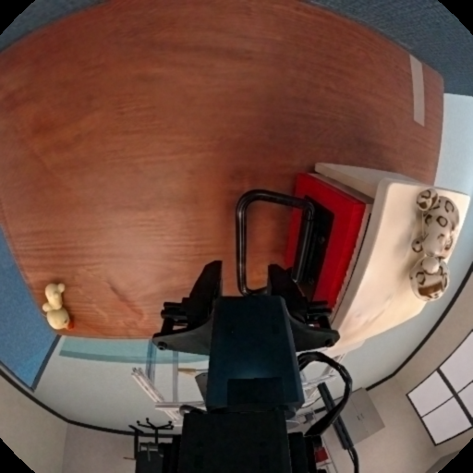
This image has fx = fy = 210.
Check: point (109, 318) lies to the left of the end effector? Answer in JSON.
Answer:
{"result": true}
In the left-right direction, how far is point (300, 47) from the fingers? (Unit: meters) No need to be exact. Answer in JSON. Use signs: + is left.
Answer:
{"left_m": -0.05}
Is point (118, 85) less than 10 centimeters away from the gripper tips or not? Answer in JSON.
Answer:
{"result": false}
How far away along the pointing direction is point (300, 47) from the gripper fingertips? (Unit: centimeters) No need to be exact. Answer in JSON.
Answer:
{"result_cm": 7}
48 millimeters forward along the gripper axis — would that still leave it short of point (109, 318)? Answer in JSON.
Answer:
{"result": false}
